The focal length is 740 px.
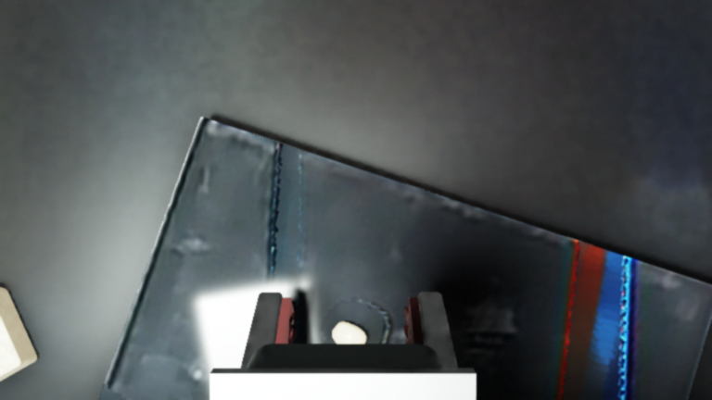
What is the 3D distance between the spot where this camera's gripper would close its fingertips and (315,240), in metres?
0.030

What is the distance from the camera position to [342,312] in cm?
19.3

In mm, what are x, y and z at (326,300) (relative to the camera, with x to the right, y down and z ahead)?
(-8, 26, 193)

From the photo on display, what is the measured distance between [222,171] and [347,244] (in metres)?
0.038

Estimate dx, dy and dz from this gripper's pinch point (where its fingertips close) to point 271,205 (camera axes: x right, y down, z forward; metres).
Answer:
(-0.021, -0.028, 0.022)

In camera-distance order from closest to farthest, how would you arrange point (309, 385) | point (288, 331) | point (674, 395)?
point (309, 385)
point (288, 331)
point (674, 395)

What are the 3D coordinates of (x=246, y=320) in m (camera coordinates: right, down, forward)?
(-0.029, 0.032, 0.193)

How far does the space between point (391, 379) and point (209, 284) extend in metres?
0.126

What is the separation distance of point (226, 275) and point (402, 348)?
4.37 inches

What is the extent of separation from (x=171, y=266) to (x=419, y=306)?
0.069 m

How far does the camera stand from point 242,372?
2.96 inches

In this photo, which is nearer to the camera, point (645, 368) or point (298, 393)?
point (298, 393)

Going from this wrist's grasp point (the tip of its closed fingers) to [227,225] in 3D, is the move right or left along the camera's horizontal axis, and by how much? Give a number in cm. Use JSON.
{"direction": "left", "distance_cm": 3.2}

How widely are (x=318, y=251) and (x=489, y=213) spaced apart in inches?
1.81

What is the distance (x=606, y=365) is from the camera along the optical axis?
0.192m

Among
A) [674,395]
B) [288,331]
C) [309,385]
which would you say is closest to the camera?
[309,385]

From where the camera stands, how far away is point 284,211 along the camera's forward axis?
7.68 inches

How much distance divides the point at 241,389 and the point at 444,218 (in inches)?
4.95

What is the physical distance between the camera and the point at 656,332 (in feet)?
0.632

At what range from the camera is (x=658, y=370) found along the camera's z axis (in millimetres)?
192

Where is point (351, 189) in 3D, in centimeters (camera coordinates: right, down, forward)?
(-0.1, -0.3, 19.6)

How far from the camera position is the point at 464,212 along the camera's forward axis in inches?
7.68

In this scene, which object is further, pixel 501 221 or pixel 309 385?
pixel 501 221

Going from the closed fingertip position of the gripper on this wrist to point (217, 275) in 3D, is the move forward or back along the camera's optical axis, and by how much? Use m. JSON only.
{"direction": "forward", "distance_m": 0.021}

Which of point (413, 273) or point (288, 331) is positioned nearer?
point (288, 331)

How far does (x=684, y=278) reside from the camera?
194mm

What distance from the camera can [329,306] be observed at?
19.3 centimetres
